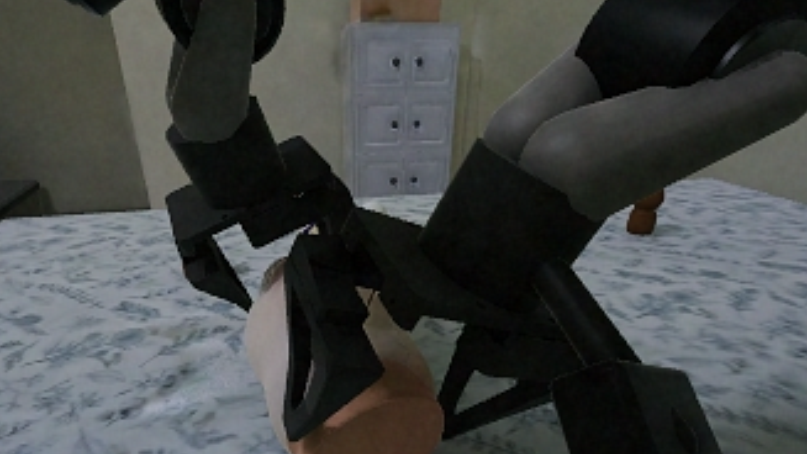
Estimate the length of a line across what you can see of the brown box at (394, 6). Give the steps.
Physical span ≈ 28.8 cm
Edge pixels: (351, 6), (439, 6)
Span in the image = 439 - 351 = 88 px
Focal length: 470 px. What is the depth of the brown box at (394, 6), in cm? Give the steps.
Distance from the camera = focal length * physical span / span in the image = 470 * 28.8 / 88 = 153.8 cm
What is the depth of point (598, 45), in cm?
16.7
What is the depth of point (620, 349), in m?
0.138
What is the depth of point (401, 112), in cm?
163.8
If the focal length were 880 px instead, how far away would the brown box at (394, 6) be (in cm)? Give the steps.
Distance from the camera = focal length * physical span / span in the image = 880 * 28.8 / 88 = 288.0 cm
